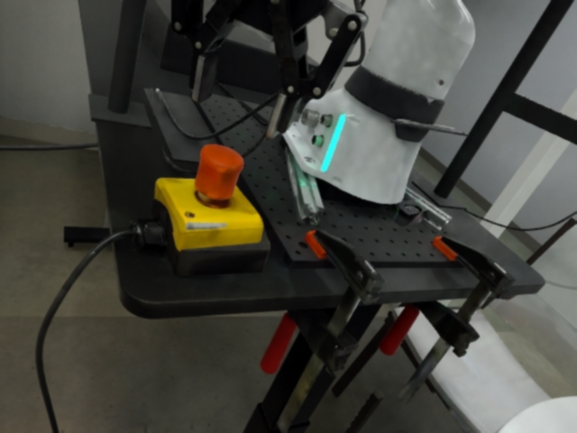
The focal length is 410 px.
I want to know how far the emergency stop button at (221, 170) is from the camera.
Around 0.333 m.

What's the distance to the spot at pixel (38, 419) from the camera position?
Around 0.979 m.

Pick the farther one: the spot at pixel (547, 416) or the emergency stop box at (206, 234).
The spot at pixel (547, 416).

